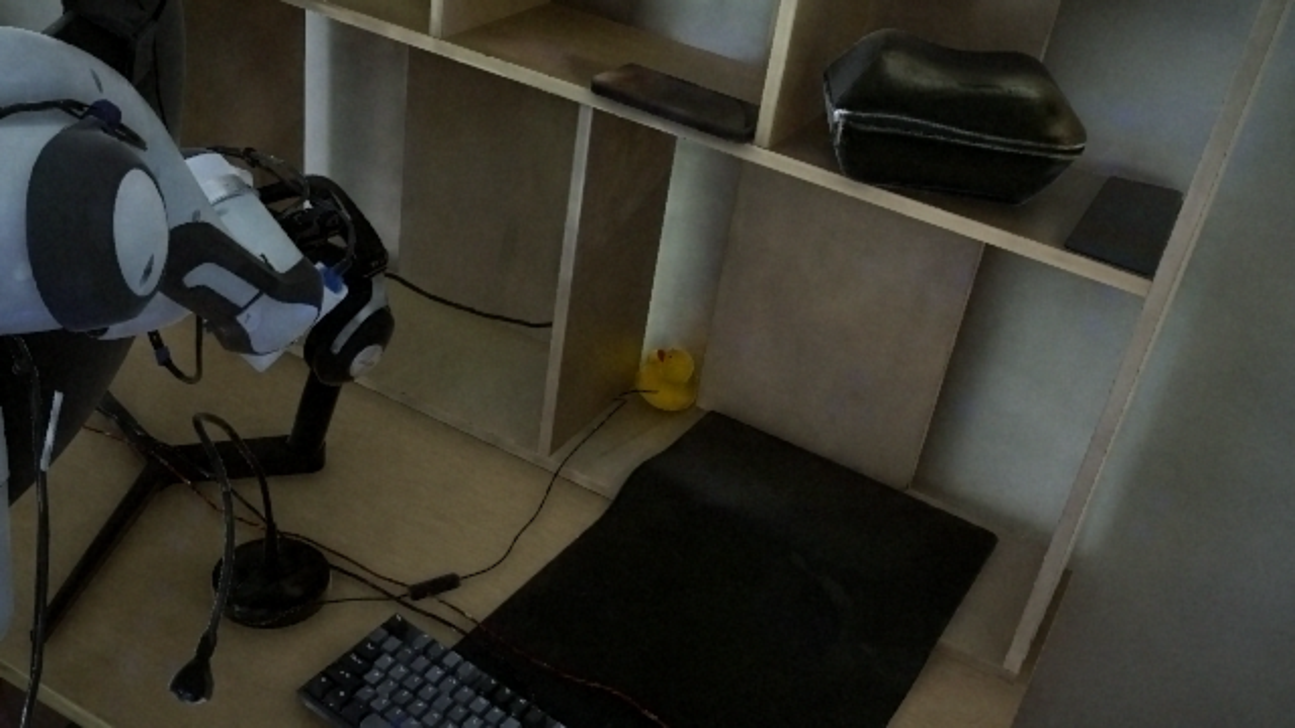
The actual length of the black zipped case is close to 0.24 m.
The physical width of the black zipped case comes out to 0.14 m.
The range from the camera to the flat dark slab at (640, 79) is 1.37 m.
